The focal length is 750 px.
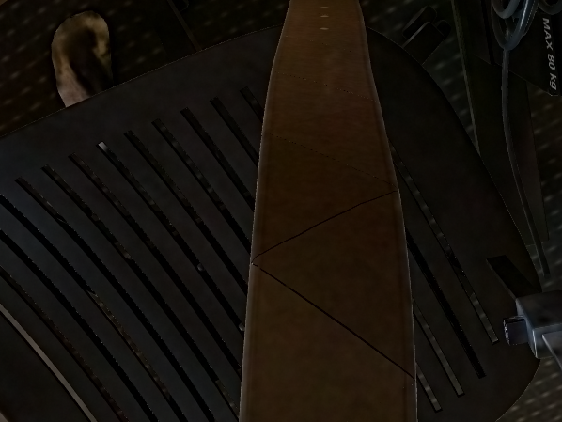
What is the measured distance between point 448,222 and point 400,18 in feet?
1.439

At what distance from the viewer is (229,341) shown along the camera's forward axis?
70.0cm

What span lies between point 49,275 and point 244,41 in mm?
286

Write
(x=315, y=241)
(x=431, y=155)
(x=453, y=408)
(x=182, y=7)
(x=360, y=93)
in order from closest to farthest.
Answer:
(x=315, y=241) → (x=360, y=93) → (x=431, y=155) → (x=453, y=408) → (x=182, y=7)

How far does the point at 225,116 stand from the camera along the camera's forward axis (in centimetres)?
90.4

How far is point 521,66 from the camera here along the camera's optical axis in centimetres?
66.3

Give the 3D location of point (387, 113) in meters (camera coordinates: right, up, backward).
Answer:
(0.084, 0.077, -0.583)

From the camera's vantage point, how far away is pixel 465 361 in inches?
25.49

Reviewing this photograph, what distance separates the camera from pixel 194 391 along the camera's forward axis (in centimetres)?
74.3

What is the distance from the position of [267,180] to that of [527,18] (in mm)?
194

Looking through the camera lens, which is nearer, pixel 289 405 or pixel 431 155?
pixel 289 405

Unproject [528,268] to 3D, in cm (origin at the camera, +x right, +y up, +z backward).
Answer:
(20.8, -4.8, -61.7)

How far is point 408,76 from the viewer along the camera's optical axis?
57.3 centimetres

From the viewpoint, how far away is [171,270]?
2.334ft

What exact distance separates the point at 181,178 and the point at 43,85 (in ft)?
1.561

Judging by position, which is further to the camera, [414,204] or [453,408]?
[453,408]

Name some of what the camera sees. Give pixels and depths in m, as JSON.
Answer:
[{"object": "black chair", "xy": [202, 231], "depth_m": 0.659}]

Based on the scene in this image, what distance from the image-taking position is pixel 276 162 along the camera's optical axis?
0.201 meters
